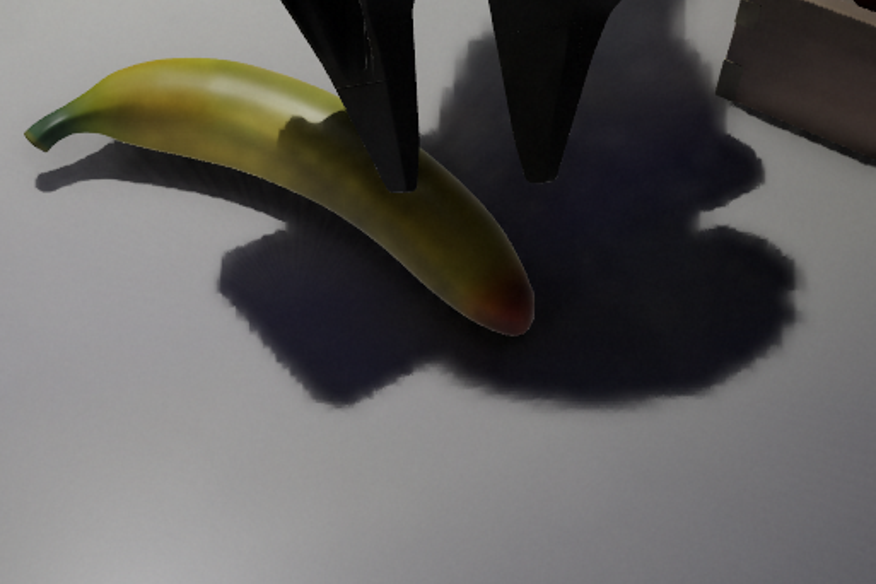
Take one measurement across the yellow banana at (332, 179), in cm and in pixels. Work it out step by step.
Actual span ≈ 15.7 cm
Opposite edges: (95, 85), (517, 253)
Span in the image = √((517 - 95)² + (253 - 85)²) = 454 px
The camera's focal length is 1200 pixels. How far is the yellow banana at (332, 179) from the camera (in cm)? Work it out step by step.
Distance = focal length · actual span / span in the image = 1200 · 15.7 / 454 = 41.5 cm
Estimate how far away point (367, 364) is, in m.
0.363
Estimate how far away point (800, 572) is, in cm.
31.3
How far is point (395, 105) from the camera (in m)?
0.348
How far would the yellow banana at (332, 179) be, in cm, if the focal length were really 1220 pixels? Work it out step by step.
Distance = focal length · actual span / span in the image = 1220 · 15.7 / 454 = 42.2 cm
